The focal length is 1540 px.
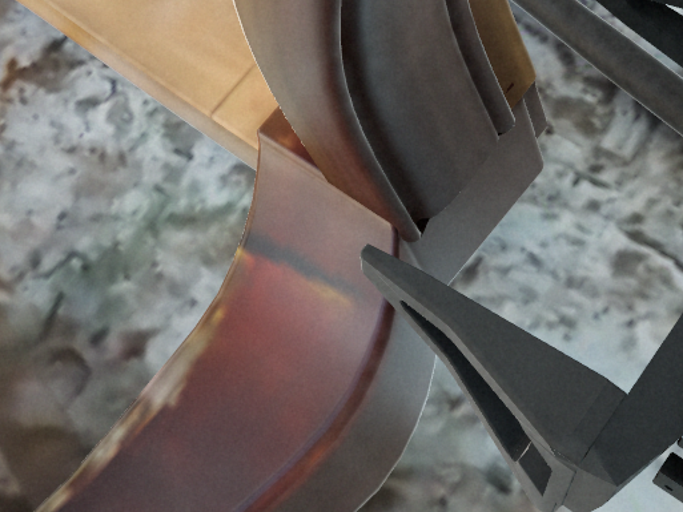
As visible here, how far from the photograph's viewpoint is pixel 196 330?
443mm

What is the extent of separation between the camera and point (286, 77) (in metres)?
0.366

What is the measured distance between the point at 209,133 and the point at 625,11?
151 mm

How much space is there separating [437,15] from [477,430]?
0.586ft

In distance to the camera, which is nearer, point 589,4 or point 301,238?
point 301,238

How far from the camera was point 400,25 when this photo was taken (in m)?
0.352

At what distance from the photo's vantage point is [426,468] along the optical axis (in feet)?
1.651

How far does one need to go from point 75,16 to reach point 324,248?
14.5cm

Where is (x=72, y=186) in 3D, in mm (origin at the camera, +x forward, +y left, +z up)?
(561, 98, 25)

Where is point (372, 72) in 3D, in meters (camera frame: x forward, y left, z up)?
(0.360, -0.007, 0.043)

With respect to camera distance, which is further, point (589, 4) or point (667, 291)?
point (589, 4)

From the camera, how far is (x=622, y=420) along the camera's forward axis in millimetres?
342

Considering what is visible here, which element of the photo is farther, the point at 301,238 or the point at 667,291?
the point at 667,291

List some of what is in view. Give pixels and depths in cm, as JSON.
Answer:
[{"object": "hammer", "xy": [579, 28], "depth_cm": 54.1}]

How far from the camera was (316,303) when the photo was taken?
0.431 m

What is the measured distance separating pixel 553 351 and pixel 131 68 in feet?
0.709

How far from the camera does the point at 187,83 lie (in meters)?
0.491

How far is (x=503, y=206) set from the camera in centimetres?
46.9
